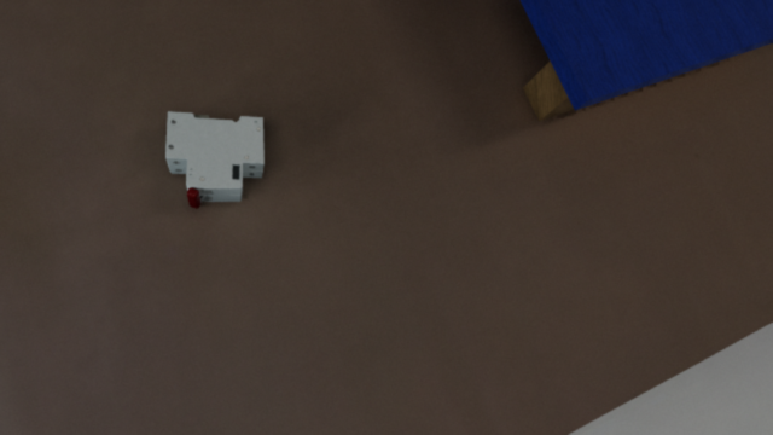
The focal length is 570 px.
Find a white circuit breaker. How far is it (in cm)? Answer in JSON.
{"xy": [207, 169], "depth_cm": 45.2}
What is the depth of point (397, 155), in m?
0.540
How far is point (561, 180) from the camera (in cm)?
58.0
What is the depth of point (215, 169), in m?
0.453
